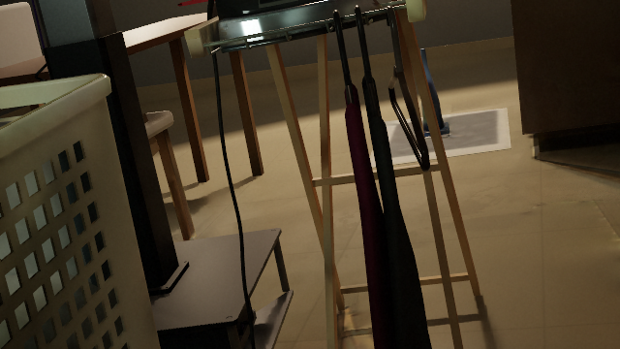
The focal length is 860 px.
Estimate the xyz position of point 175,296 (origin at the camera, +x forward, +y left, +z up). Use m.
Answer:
(1.891, 0.295, -0.267)

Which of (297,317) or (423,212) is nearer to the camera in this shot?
(297,317)

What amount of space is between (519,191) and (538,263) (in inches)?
26.38

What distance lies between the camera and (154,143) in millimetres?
3029

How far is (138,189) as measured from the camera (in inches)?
74.04

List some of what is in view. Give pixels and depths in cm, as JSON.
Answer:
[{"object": "white laundry basket", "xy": [46, 134], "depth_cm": 64.2}, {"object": "black garment", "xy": [406, 309], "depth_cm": 102.8}, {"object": "dark clothes hanger", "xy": [417, 145], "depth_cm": 110.0}]

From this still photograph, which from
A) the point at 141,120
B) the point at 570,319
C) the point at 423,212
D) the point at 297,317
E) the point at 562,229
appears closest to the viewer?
the point at 141,120

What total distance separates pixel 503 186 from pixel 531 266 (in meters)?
0.768

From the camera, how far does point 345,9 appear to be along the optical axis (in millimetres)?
1209

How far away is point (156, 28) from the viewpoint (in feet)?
11.208

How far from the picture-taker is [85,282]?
2.241 feet

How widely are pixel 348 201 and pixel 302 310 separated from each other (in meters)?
0.977

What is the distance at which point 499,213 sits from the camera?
115.30 inches

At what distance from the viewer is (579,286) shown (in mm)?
2282

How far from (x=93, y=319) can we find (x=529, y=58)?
295.6 cm

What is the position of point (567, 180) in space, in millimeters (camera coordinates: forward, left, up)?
(3123, -934, -23)

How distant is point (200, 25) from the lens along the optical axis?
1.222 metres

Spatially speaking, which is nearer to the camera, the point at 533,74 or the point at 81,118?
the point at 81,118
